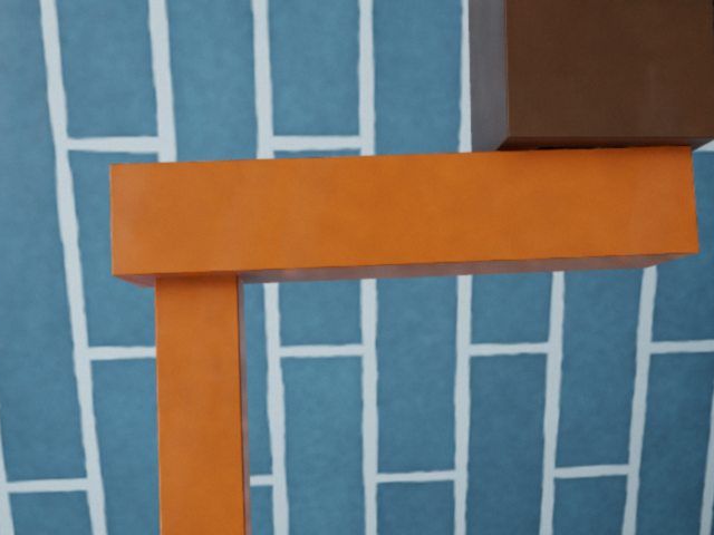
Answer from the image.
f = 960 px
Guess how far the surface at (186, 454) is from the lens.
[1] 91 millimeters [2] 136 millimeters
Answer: 2
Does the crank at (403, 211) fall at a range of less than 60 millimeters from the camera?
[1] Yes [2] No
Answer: 2
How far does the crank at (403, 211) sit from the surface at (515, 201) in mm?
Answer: 16 millimeters
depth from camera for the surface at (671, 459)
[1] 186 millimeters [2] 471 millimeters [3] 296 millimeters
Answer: 2
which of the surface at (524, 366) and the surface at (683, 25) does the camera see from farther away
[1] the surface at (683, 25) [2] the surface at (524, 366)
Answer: 2
